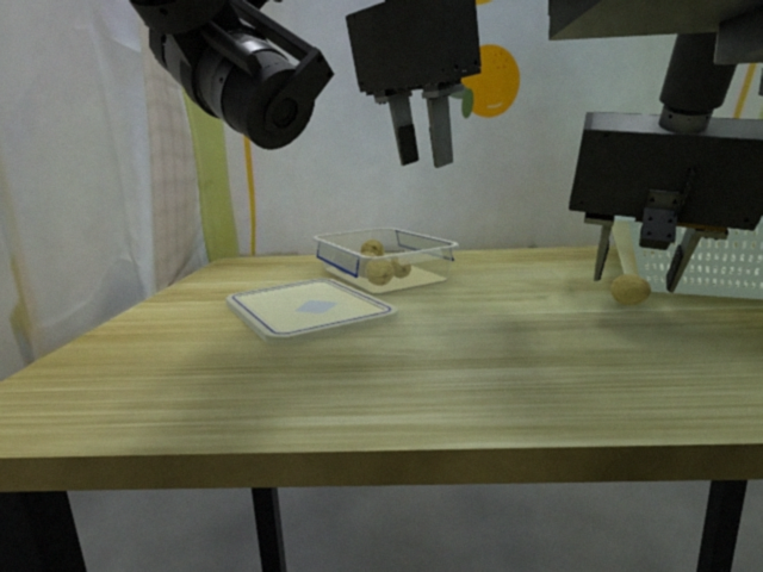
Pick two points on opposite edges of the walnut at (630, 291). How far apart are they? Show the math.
Actual size ≈ 3.5 cm
Opposite edges: (630, 274), (630, 306)
Size in pixels = 306 − 274 = 32 px
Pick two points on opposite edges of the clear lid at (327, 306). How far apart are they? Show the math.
Actual size ≈ 15.3 cm
Opposite edges: (244, 321), (376, 298)
Size in pixels = √((376 − 244)² + (321 − 298)²) = 134 px
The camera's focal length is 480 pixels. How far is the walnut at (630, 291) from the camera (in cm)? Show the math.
Depth = focal length × actual size / size in pixels = 480 × 3.5 / 32 = 52.5 cm
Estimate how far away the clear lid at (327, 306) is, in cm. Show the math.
Depth = focal length × actual size / size in pixels = 480 × 15.3 / 134 = 54.8 cm
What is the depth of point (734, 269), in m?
0.524
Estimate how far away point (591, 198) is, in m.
0.461
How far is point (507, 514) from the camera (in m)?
1.251
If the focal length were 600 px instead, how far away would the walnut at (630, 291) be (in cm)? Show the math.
Depth = focal length × actual size / size in pixels = 600 × 3.5 / 32 = 65.6 cm
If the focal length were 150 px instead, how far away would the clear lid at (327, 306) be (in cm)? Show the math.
Depth = focal length × actual size / size in pixels = 150 × 15.3 / 134 = 17.1 cm
